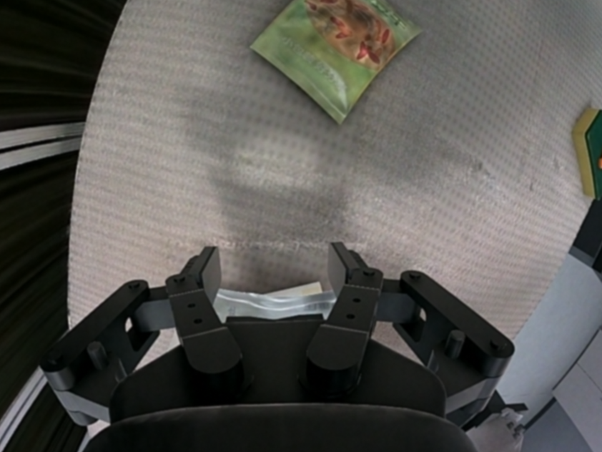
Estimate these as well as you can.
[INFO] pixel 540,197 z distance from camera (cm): 26
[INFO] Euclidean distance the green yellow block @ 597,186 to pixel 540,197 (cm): 11
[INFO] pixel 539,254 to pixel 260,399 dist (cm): 40
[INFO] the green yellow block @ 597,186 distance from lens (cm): 23
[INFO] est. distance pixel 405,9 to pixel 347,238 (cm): 21
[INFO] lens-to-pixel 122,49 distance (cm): 17
